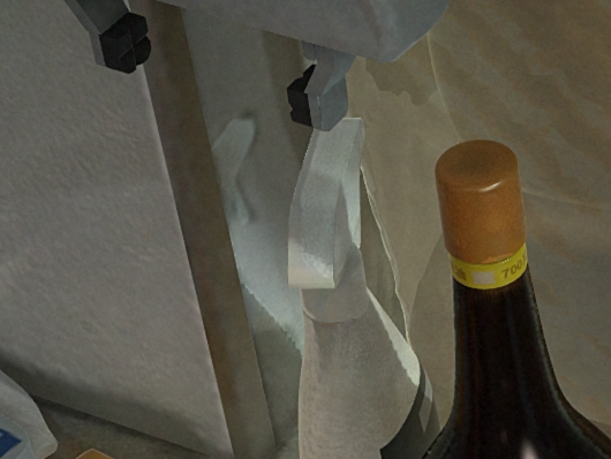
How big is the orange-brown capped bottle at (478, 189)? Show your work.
Actual size: about 4.8 cm
Opposite edges: (472, 139), (488, 262)
Size in the image = sqrt((488 - 472)^2 + (262 - 139)^2) = 124 px
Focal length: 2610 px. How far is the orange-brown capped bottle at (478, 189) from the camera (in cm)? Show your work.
Depth = focal length * actual size / size in the image = 2610 * 4.8 / 124 = 101.0 cm
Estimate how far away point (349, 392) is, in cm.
113.4
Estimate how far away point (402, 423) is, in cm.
116.4
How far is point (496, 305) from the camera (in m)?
1.021
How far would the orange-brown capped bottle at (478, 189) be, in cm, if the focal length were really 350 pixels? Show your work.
Depth = focal length * actual size / size in the image = 350 * 4.8 / 124 = 13.5 cm
